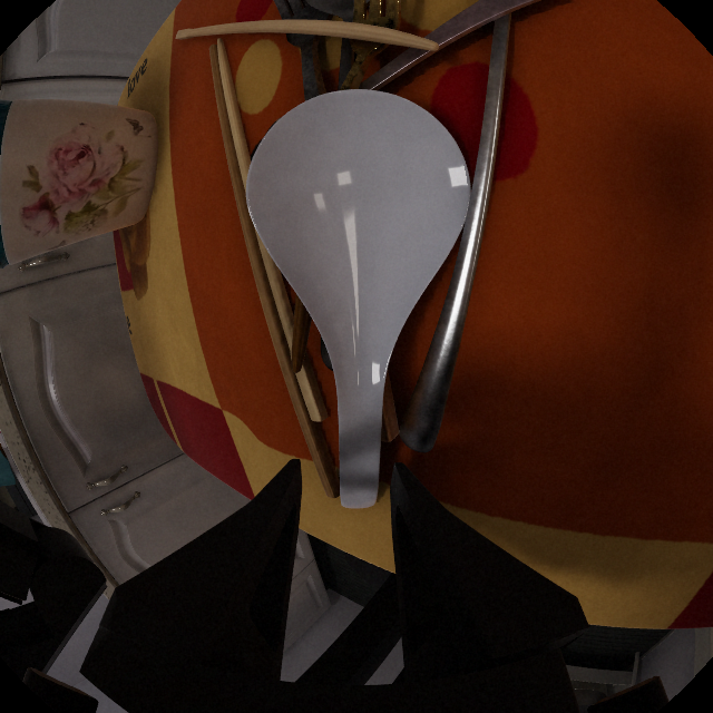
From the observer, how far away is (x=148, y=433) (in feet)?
2.055

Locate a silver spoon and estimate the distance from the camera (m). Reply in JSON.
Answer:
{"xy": [442, 365], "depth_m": 0.092}

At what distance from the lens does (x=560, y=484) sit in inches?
3.16

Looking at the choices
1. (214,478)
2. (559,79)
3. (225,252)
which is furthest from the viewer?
(214,478)

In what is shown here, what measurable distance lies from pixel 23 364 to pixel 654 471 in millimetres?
793

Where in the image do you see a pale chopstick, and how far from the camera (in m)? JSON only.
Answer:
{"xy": [309, 29], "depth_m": 0.065}

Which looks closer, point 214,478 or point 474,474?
point 474,474

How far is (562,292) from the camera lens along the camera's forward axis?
0.068 m

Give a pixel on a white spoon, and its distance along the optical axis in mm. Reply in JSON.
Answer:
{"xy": [357, 210], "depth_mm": 81}

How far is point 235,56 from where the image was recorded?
10.1cm

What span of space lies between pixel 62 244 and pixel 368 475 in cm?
24.8

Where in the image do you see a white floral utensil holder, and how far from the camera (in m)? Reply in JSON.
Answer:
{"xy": [52, 157], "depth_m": 0.098}

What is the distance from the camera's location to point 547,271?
0.069 m

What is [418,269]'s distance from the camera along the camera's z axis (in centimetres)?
8.4

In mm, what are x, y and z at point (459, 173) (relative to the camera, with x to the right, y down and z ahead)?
(27, -48, 71)

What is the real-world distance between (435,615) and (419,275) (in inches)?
3.85

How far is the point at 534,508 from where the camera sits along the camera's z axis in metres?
0.088

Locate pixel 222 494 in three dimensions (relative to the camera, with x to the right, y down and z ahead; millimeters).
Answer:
(-378, 388, 795)

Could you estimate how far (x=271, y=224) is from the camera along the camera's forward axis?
0.251ft

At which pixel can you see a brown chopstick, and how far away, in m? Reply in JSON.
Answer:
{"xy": [270, 310], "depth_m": 0.124}

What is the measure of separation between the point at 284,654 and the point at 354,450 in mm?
1656
